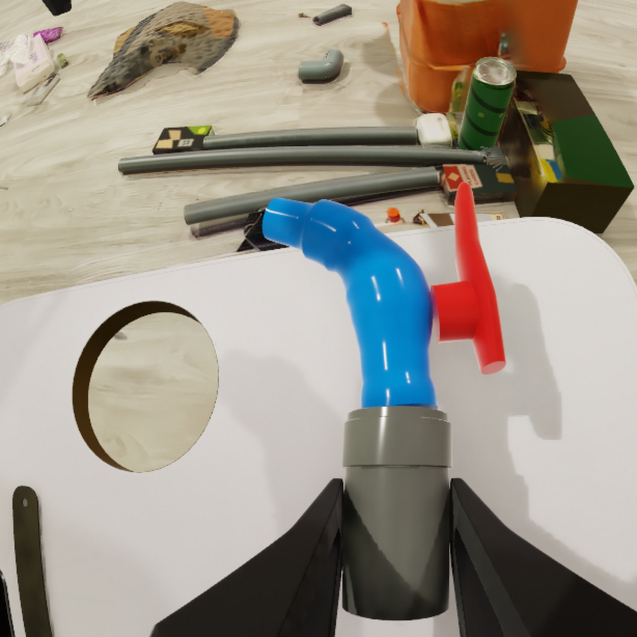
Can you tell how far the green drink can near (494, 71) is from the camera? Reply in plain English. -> Estimated at 424 mm.
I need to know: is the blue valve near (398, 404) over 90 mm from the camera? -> Yes
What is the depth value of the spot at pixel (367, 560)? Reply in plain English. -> The camera is 99 mm from the spot at pixel (367, 560).
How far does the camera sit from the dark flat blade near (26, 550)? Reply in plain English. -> 174 mm from the camera.
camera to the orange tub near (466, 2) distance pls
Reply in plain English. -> The depth is 409 mm.
